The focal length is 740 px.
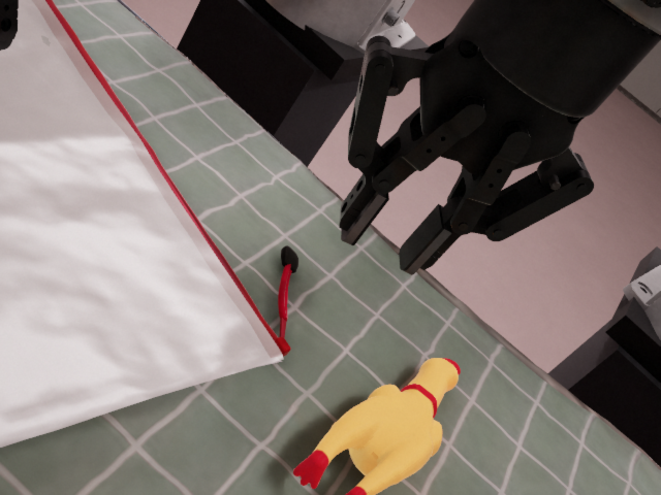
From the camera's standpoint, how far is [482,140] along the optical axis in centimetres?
35.5

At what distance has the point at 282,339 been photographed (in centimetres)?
38.6

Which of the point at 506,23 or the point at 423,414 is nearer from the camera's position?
the point at 506,23

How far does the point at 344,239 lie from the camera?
0.394 meters

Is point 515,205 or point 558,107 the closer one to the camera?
point 558,107

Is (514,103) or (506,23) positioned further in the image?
(514,103)

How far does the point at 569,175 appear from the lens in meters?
0.370

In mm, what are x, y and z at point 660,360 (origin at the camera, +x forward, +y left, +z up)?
(607, -272, -93)

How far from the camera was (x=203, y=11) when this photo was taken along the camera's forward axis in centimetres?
72.0

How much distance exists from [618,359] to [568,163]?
1.001ft

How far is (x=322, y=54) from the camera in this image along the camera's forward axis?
2.231 ft

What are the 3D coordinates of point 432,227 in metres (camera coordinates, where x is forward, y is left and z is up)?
(0.398, -0.055, 0.011)

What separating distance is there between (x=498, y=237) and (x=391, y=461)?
0.129 metres

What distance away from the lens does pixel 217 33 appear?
719 millimetres

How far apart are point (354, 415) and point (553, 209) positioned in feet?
0.475

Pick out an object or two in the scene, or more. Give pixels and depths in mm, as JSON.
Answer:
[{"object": "yellow rubber chicken", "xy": [409, 433], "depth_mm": 359}]

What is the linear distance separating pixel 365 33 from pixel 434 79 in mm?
384

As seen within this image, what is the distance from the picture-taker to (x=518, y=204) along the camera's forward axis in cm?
38.1
